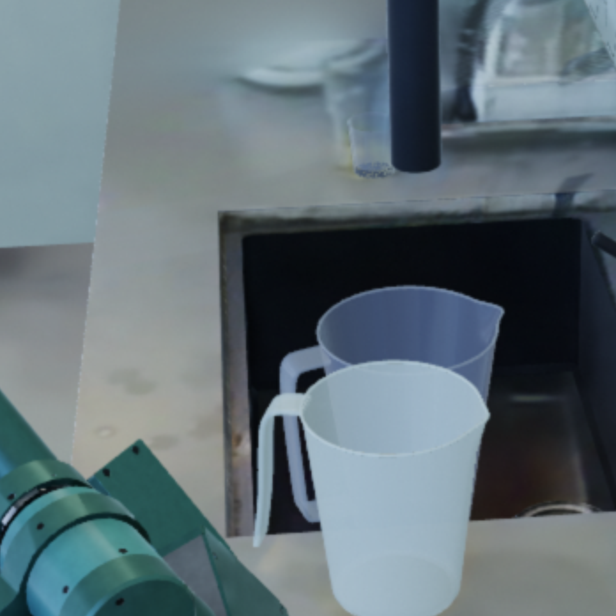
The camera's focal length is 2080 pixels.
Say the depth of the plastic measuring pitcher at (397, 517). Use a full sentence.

The plastic measuring pitcher at (397, 517) is at a depth of 1.43 meters.

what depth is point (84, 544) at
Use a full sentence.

The estimated depth of point (84, 544) from the camera is 0.82 meters.

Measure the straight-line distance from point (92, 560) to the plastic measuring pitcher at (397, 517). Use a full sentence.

Taking depth into account, point (92, 560) and the plastic measuring pitcher at (397, 517) are 0.63 meters apart.

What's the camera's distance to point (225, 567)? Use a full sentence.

The range from the camera to point (225, 567) is 1.01 meters.

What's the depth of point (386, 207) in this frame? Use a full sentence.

Looking through the camera, point (386, 207) is about 2.11 meters away.

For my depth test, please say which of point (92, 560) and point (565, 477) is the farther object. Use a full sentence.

For point (92, 560) versus point (565, 477), the deeper object is point (565, 477).

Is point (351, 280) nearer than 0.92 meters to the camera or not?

No

